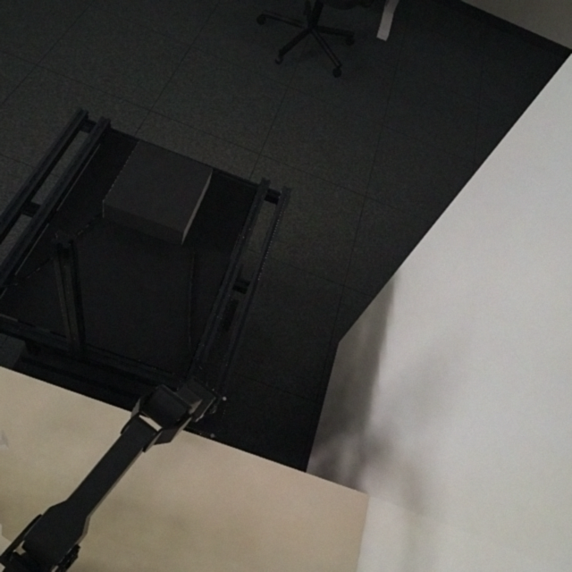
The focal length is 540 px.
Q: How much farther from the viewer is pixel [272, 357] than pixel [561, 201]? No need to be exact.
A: 1.3 m
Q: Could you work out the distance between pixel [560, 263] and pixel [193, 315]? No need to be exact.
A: 0.9 m
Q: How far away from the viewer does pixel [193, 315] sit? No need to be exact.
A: 1.4 m
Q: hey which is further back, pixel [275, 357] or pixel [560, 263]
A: pixel [275, 357]
